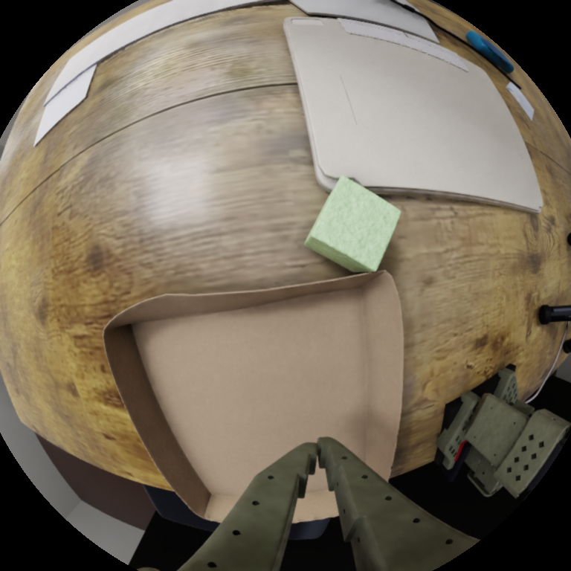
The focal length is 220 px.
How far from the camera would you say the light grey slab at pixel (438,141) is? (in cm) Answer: 11.0 cm
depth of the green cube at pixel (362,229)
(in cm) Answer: 9.1 cm
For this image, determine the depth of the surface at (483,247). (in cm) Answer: 12.7 cm
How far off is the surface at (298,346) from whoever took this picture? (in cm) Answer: 12.6 cm
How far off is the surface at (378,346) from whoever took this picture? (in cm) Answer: 11.7 cm
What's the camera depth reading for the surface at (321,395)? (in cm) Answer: 12.8 cm
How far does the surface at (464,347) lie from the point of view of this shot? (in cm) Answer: 13.0 cm
